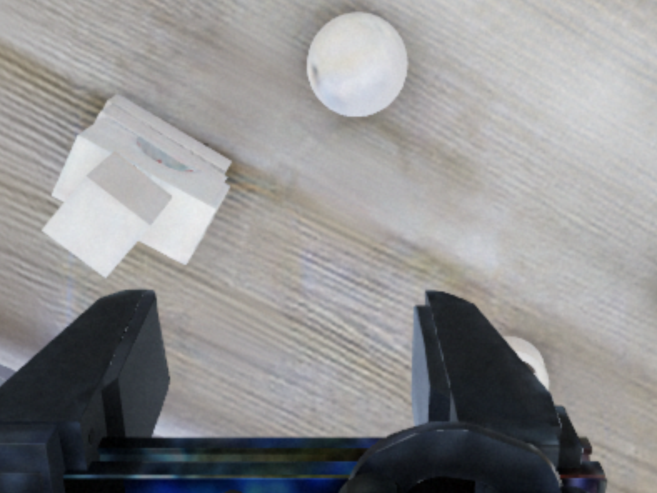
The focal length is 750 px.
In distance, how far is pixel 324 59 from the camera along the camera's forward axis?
0.298 metres

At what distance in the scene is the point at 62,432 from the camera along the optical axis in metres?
0.112

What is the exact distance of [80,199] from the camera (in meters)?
0.272

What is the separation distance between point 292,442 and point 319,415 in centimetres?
30.0

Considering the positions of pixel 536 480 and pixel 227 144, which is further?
pixel 227 144

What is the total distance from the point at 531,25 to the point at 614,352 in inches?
6.83

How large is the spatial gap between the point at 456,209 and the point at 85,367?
25.8 centimetres

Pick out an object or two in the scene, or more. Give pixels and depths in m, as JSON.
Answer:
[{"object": "arch", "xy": [187, 189], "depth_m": 0.305}, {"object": "wooden ball", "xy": [361, 84], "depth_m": 0.296}, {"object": "cube", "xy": [94, 214], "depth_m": 0.274}]

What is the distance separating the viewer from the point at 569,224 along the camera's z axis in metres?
0.358

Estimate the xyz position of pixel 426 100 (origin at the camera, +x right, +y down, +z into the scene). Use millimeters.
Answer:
(44, -66, 339)

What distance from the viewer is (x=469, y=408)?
11.4 centimetres

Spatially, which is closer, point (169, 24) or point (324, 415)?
point (169, 24)

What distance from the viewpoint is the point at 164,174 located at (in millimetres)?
306

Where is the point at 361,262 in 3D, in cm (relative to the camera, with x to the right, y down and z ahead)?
(1.6, 0.8, 37.5)

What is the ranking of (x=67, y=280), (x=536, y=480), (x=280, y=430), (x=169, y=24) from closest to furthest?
(x=536, y=480) < (x=169, y=24) < (x=67, y=280) < (x=280, y=430)

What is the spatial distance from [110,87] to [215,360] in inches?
5.98

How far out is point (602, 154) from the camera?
343mm

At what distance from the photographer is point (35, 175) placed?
0.368m
